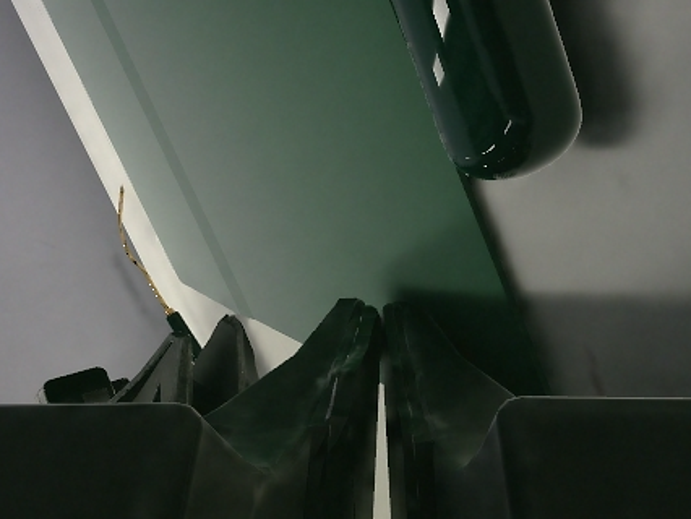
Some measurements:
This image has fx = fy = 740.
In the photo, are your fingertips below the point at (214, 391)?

No.

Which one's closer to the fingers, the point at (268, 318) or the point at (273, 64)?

The point at (273, 64).

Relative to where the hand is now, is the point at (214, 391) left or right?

Left.

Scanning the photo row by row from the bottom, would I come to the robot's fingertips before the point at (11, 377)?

No.

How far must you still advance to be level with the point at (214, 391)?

102mm.

